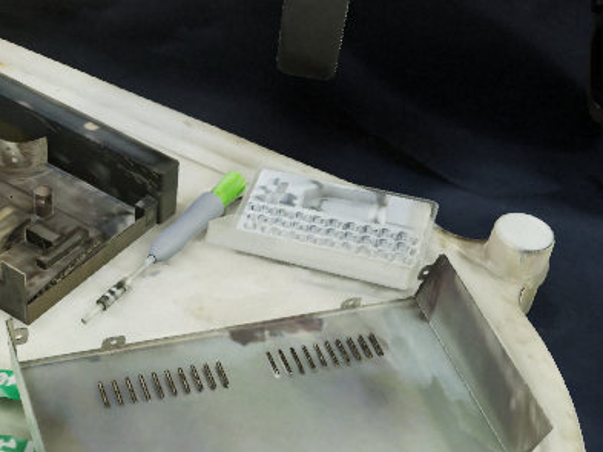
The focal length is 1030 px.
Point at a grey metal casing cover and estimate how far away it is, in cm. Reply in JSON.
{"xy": [479, 422], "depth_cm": 56.3}
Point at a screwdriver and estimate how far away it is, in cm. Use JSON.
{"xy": [201, 213], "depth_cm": 65.7}
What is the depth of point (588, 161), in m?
0.827
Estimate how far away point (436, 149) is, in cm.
81.7
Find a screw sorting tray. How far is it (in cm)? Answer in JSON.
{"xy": [350, 218], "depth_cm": 66.0}
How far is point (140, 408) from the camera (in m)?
0.520
